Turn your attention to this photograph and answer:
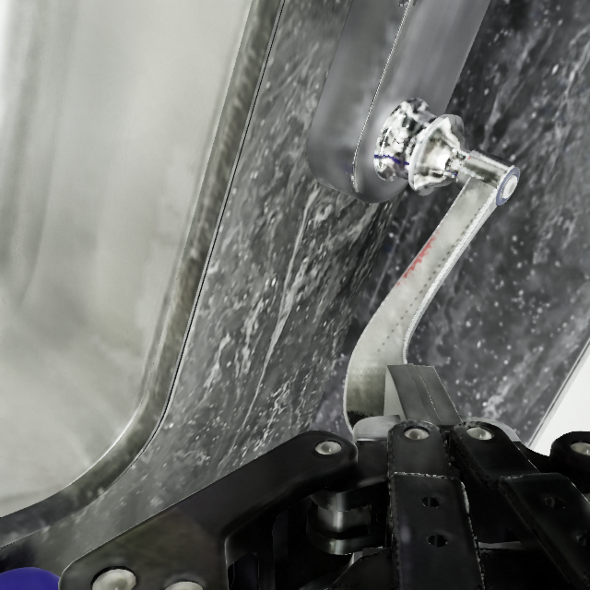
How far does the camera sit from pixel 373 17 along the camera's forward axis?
0.20 meters

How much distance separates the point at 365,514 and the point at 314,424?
22.8cm

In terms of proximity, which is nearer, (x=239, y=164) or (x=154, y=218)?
(x=239, y=164)

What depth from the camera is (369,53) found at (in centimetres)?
20.4

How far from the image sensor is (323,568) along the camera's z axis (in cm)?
12.0

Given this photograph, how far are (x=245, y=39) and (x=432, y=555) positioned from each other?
16.2 cm

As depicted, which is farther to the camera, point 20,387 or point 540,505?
point 20,387

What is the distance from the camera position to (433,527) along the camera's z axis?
90 mm

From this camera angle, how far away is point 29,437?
256 millimetres

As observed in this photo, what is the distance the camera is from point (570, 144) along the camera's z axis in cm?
24.7

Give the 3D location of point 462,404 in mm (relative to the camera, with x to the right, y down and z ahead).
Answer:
(78, 51, 289)

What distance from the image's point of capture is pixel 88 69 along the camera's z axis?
24.5 cm

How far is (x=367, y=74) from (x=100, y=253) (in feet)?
0.42

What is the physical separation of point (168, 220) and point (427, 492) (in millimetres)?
158

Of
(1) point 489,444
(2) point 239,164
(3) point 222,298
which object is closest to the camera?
(1) point 489,444

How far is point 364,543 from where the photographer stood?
12.1cm

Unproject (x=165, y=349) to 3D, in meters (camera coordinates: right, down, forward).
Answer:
(-0.049, 0.021, 0.235)
